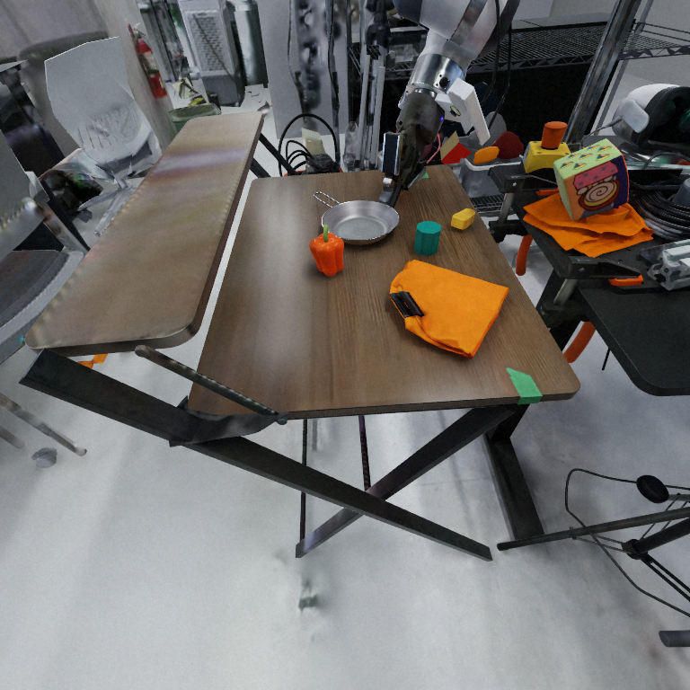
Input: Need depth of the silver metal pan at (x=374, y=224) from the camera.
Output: ~66.0 centimetres
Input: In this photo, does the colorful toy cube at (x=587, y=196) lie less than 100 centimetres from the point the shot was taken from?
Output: yes
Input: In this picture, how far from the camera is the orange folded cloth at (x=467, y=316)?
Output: ~46.3 centimetres
